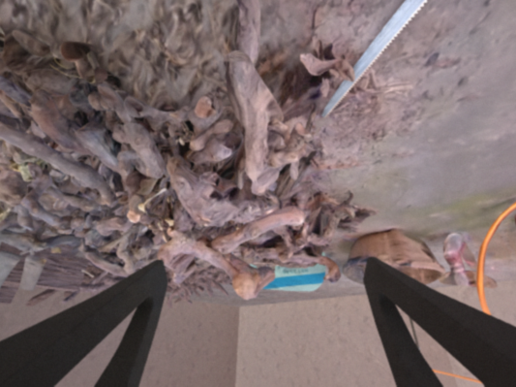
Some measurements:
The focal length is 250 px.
[request] What's the left/right, up/down, in/out move that gets the jaws onto the root at (240, 64), in inches? Just the number. Count right and down and forward as positive.
[reply] -1.2, -3.4, +11.9
[request] The thick root at (224, 246): still ahead of the fingertips after they advance 20 in in the direction they face? Yes or no?
[reply] No.
[request] Forward distance along the gripper's axis, fingertips to the spot at pixel (256, 34), in inches? Just the number.
[reply] 16.7
[request] Left or right of the gripper: the thick root at (224, 246)?
[reply] left
[request] Is the robot's tool lined up with the spot at pixel (256, 34), allowing 2 in of error? Yes or no?
[reply] No.
